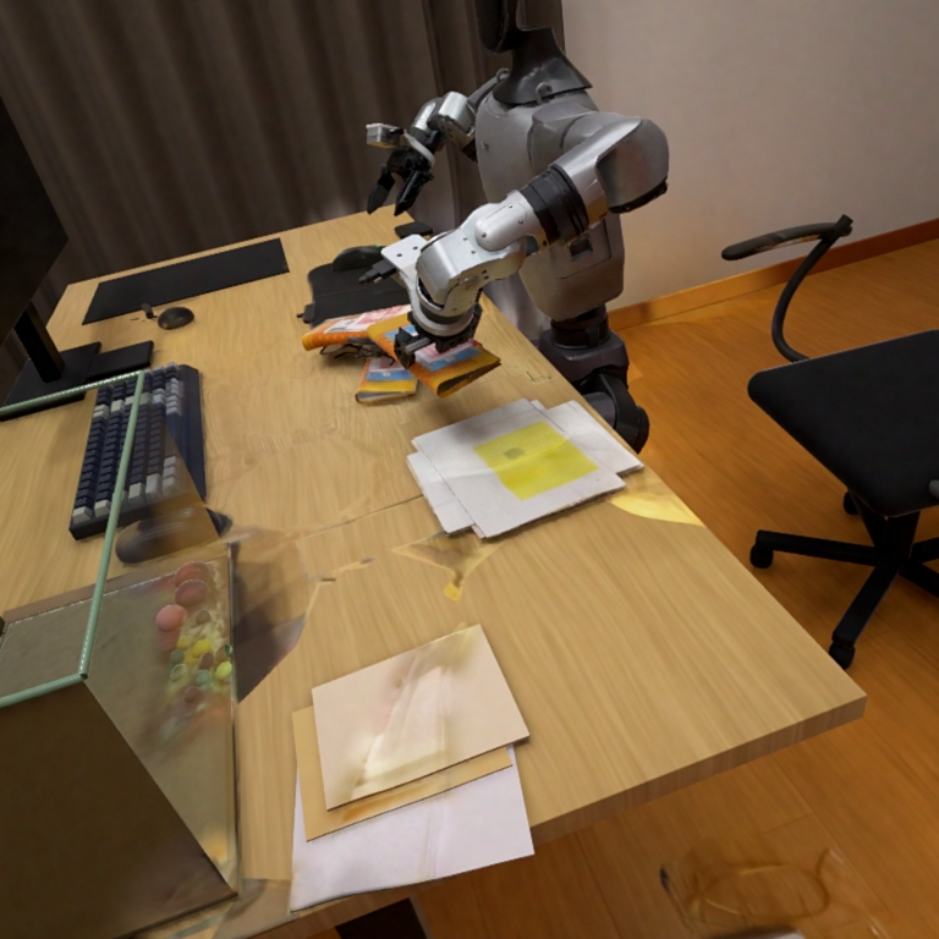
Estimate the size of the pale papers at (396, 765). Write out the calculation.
Actual span ≈ 16.9 cm
Opposite edges: (296, 789), (529, 735)
Apparent span = √((529 - 296)² + (789 - 735)²) = 239 px
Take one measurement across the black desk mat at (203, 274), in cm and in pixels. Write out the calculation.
Actual span ≈ 42.0 cm
Opposite edges: (89, 304), (284, 254)
Apparent span = √((284 - 89)² + (304 - 254)²) = 201 px
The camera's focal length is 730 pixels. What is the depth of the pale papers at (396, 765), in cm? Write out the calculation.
Distance from the camera = focal length · actual span / apparent span = 730 · 16.9 / 239 = 51.6 cm
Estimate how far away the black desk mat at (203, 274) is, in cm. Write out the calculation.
Distance from the camera = focal length · actual span / apparent span = 730 · 42.0 / 201 = 152.5 cm
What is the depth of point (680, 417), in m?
2.225
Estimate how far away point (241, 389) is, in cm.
108.0
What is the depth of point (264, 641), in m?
0.647
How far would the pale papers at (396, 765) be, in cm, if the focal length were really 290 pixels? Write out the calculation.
Distance from the camera = focal length · actual span / apparent span = 290 · 16.9 / 239 = 20.5 cm
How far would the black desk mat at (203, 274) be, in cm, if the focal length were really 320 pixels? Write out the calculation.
Distance from the camera = focal length · actual span / apparent span = 320 · 42.0 / 201 = 66.9 cm
